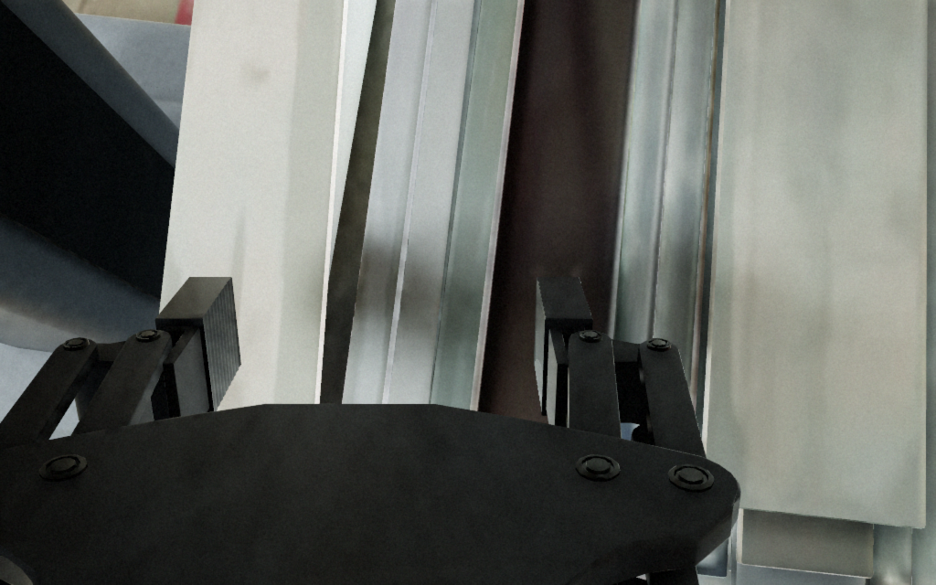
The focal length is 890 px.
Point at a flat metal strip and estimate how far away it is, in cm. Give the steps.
Position in the image: (803, 163)
Opposite edges: (712, 263), (926, 264)
Apparent span = √((926 − 712)² + (264 − 263)²) = 214 px
Actual span ≈ 4.9 cm
Distance from the camera = focal length × actual span ÷ apparent span = 890 × 4.9 ÷ 214 = 20.4 cm
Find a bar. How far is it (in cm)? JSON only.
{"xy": [645, 228], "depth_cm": 22.4}
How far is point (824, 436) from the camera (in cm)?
19.6
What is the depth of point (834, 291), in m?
0.203
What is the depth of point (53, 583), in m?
0.082
